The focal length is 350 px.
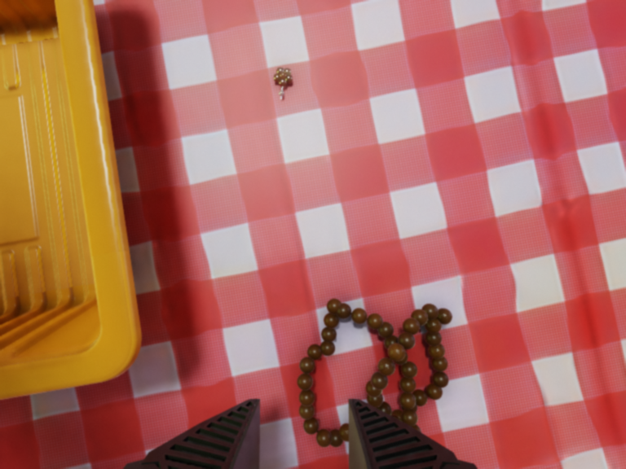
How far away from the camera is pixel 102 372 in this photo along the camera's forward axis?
0.12 meters

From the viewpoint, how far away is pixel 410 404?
168mm

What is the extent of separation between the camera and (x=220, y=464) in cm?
9.3

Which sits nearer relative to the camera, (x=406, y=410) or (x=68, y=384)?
(x=68, y=384)

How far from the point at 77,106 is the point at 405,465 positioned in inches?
6.14

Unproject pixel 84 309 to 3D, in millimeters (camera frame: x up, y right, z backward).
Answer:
(-36, -110, -166)

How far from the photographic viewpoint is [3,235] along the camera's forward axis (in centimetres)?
18.0

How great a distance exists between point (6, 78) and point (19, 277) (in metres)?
0.10

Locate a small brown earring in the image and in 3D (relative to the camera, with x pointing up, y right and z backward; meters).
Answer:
(279, 76), at (0.084, -0.018, -0.184)

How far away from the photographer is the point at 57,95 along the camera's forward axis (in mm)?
184

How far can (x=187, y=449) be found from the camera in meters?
0.10

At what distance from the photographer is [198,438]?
105 millimetres

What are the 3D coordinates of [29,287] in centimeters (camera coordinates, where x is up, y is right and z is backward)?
(-2.8, -14.7, -17.9)

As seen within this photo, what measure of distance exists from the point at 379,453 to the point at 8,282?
19.6 centimetres

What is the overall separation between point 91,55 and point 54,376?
11.3 cm

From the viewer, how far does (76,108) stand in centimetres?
12.2

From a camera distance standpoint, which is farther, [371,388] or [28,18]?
[28,18]

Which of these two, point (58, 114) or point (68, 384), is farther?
point (58, 114)

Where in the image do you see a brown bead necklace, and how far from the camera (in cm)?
(404, 340), 15.8 cm
